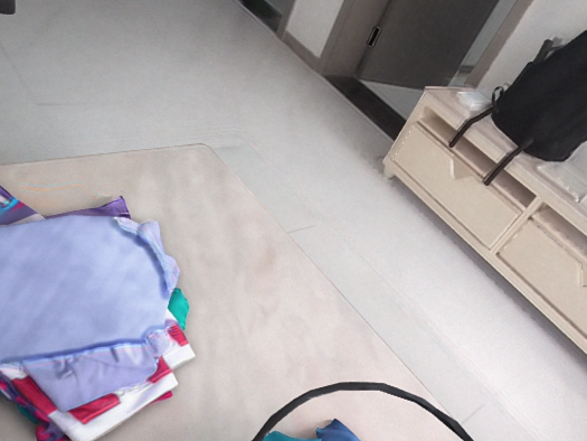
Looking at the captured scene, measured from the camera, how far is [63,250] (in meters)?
0.706

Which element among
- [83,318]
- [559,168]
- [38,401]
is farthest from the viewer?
[559,168]

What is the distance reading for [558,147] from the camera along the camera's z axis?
180.0 cm

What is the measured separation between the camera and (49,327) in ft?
1.997

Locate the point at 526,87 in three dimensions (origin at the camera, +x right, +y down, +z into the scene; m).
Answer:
(0.861, -0.489, 1.846)

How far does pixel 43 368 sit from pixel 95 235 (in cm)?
23.6

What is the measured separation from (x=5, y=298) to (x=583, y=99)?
1.792 meters

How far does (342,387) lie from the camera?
310 mm

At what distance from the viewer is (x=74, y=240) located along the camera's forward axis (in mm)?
728

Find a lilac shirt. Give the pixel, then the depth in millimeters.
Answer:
[67,340], 604 millimeters

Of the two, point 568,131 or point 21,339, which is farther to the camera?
point 568,131

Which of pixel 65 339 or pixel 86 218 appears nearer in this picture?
pixel 65 339

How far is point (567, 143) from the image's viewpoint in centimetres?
179.1

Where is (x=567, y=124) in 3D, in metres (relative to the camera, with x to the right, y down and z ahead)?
(0.960, -0.334, 1.742)

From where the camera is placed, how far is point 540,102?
1.777 m

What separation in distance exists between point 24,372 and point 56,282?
134 millimetres

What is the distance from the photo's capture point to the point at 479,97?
6.814ft

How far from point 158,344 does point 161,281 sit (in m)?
0.112
